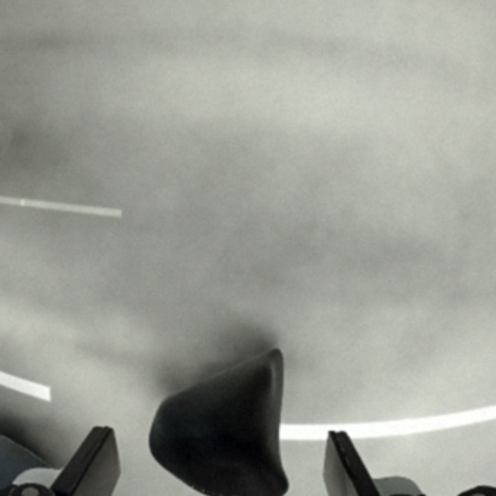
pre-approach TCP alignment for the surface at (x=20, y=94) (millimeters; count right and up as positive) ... -98, 140
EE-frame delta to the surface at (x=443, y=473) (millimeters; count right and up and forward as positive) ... 117, -58, 30
